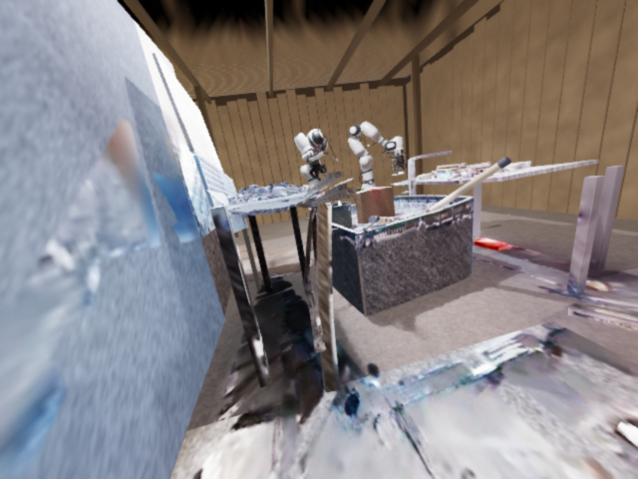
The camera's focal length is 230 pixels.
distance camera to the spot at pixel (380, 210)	1.83 meters
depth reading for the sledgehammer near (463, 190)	1.28 meters
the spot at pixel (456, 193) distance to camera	1.32 meters
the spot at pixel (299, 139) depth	1.58 meters
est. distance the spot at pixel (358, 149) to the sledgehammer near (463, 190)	1.34 meters
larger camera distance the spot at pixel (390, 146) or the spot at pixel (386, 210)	the spot at pixel (390, 146)
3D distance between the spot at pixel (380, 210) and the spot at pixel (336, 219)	0.41 meters
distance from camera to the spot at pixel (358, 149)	2.37 meters
